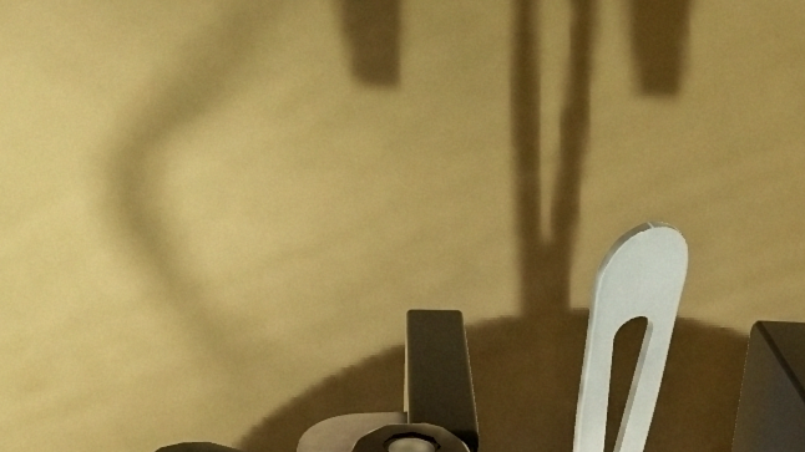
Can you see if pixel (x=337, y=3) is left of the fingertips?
Yes
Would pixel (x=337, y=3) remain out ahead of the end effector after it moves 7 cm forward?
No
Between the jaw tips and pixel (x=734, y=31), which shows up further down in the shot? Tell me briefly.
The jaw tips are further down in the shot.
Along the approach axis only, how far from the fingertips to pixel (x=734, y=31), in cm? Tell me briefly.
Measured along the approach axis, the fingertips are short of pixel (x=734, y=31) by 5.2 cm.
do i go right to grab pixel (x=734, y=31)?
Yes
